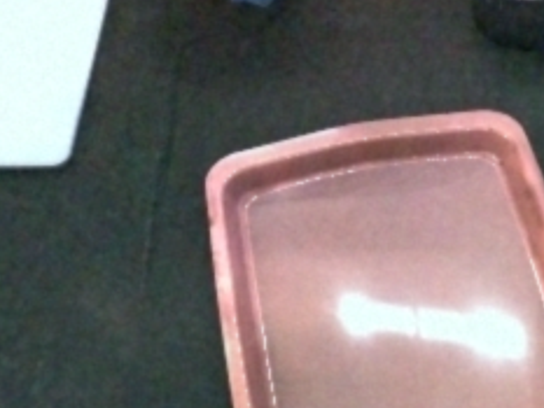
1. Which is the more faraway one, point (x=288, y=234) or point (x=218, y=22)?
point (x=218, y=22)
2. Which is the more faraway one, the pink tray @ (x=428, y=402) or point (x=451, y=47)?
point (x=451, y=47)
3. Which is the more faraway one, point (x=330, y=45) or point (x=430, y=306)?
point (x=330, y=45)
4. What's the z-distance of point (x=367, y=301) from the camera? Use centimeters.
59.2
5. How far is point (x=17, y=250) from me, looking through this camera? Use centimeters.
63.6
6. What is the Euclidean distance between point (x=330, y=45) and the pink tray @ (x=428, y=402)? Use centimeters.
22.2
